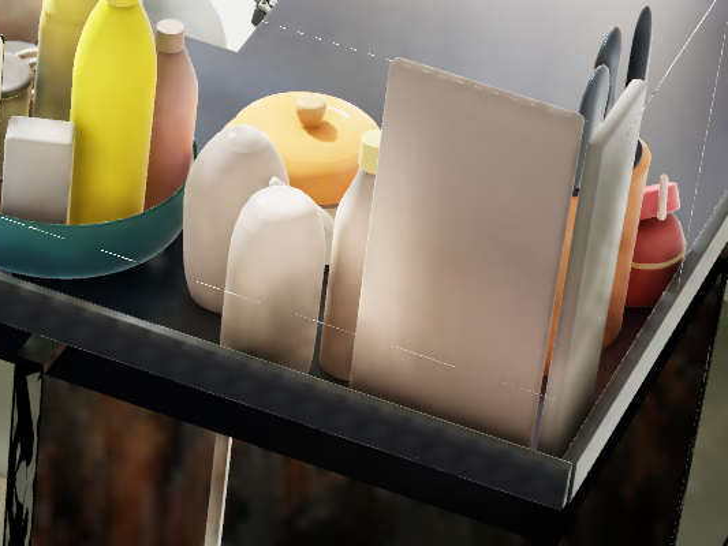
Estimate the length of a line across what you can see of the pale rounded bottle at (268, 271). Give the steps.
Physical size ≈ 8.8 cm
Edge pixels: (228, 265), (322, 281)
Size in pixels = √((322 - 228)² + (281 - 265)²) = 95 px
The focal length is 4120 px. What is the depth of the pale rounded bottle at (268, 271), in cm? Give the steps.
Depth = focal length × physical size / size in pixels = 4120 × 8.8 / 95 = 381.6 cm
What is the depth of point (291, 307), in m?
3.816
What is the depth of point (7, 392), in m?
4.678
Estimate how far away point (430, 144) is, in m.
3.642
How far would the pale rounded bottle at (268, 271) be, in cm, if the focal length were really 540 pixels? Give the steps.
Depth = focal length × physical size / size in pixels = 540 × 8.8 / 95 = 50.0 cm
